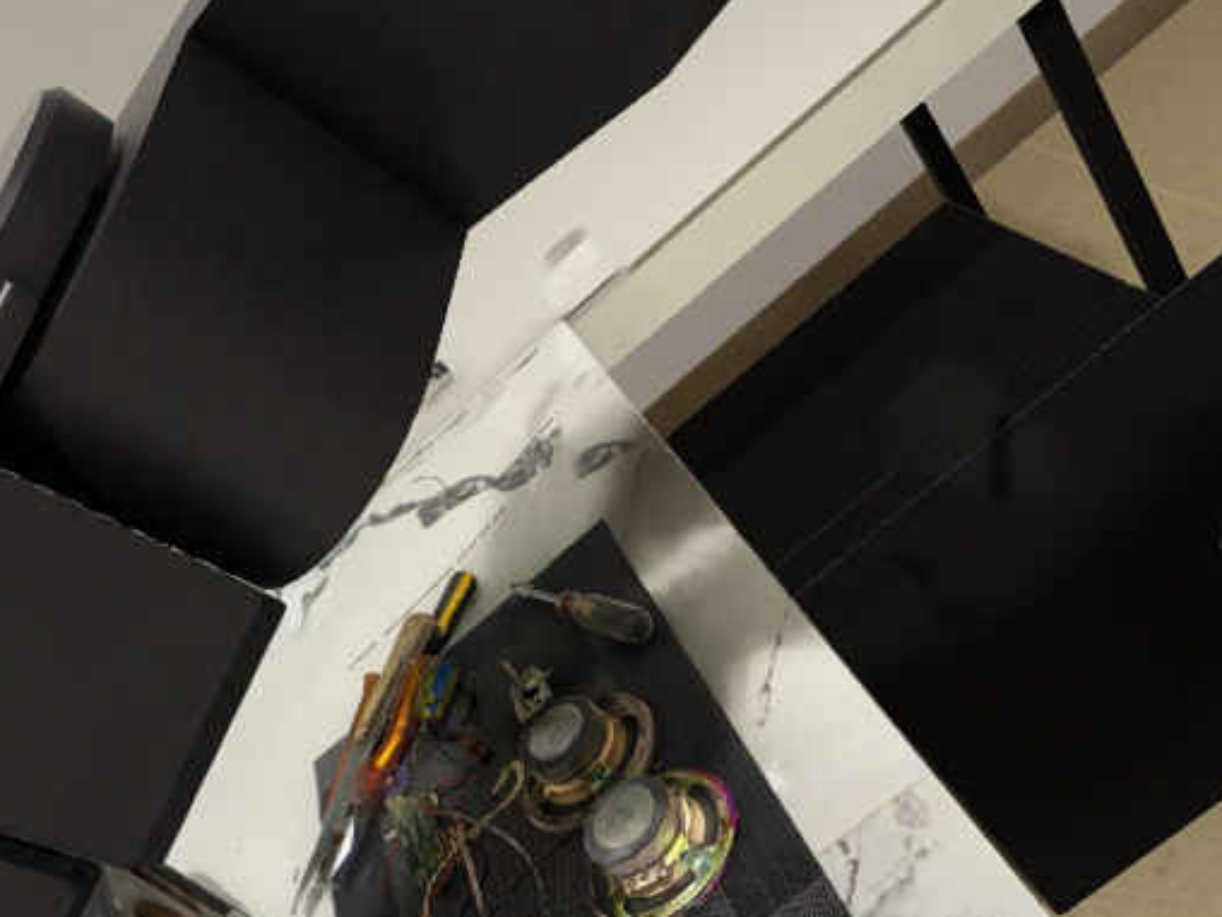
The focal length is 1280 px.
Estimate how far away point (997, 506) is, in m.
1.22
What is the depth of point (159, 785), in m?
0.31
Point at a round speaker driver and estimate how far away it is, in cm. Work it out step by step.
Pixel: (633, 833)
Edge pixels: (586, 852), (735, 852)
Apparent span = 735 - 586 = 149 px
Real span ≈ 7.2 cm
Depth = focal length · real span / apparent span = 1280 · 7.2 / 149 = 61.9 cm
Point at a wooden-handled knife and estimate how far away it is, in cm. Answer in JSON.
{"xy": [386, 691], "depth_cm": 84.6}
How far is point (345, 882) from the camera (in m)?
0.79
